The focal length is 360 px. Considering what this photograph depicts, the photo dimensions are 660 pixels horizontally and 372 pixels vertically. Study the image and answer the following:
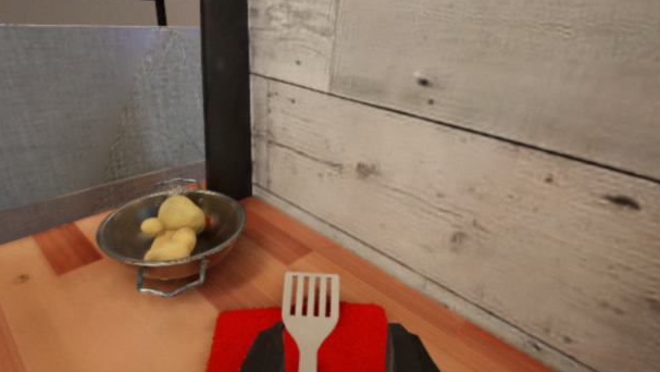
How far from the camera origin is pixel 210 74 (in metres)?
0.28

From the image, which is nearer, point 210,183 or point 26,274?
point 26,274

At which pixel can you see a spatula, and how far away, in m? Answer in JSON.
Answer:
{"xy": [309, 345], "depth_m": 0.194}

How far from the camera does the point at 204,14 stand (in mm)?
262

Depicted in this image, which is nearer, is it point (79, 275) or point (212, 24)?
point (79, 275)

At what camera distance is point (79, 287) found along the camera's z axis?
22.8cm

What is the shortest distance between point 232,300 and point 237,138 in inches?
5.76

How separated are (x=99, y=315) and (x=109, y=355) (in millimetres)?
32

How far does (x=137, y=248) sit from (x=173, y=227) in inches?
1.35

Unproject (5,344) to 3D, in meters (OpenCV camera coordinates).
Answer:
(-0.172, 0.084, 0.188)

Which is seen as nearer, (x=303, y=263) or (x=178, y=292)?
(x=178, y=292)

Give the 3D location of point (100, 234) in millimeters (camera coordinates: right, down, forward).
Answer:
(-148, 31, 229)

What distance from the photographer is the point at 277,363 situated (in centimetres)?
11.9

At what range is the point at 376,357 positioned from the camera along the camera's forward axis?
192 millimetres

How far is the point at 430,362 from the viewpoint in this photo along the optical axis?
0.399 feet

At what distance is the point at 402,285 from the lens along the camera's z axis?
25.4 cm

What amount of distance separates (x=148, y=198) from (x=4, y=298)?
0.332 ft

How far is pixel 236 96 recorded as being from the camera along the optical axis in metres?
0.30
